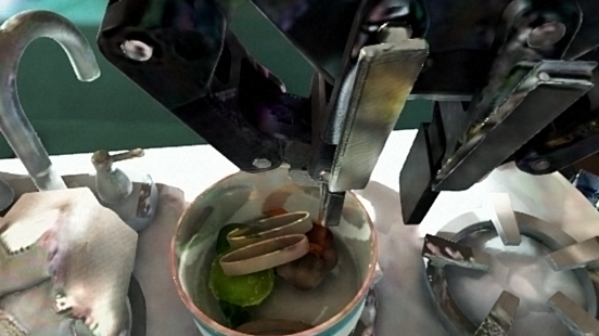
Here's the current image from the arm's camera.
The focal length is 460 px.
To grasp the beige oval ring near (x=270, y=247), the gripper must open about 0.018 metres.
The distance between the lens and the beige oval ring near (x=270, y=247) is 0.297 metres.
The actual length of the beige oval ring near (x=270, y=247) is close to 0.056 metres.
